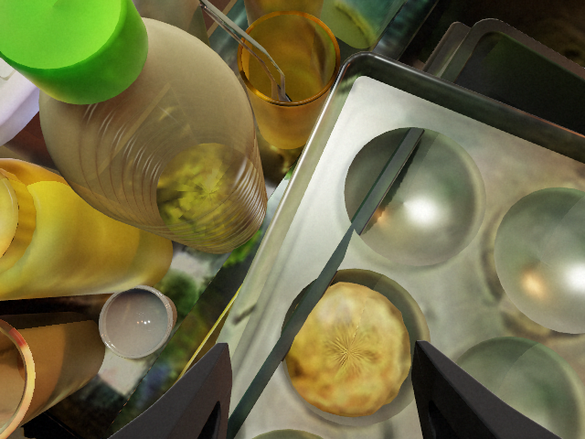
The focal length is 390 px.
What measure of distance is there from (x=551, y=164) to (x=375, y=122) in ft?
0.272

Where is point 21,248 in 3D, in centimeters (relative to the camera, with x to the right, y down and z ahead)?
(-10.2, 1.1, 14.5)

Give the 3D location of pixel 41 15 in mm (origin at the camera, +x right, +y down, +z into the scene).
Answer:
(-55, -45, 85)

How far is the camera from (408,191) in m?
0.194

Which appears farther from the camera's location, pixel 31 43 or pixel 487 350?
pixel 487 350

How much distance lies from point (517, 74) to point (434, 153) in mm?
70

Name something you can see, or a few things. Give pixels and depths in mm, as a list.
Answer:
- thin metal utensil (281, 89): 277 mm
- round snack (370, 341): 161 mm

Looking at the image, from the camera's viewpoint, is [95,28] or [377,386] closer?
[95,28]

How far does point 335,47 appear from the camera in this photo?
23.7cm

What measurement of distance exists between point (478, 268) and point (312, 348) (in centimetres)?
8.1

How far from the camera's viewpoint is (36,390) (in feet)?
0.689

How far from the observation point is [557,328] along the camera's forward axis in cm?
16.8

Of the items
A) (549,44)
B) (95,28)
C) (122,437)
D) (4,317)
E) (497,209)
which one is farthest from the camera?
(549,44)

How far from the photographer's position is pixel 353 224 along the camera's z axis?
17.3 centimetres

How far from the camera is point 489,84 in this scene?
0.733 ft

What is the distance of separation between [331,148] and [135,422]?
0.138m

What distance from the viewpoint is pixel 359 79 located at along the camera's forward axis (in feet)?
0.606

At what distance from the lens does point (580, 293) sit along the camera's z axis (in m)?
0.181
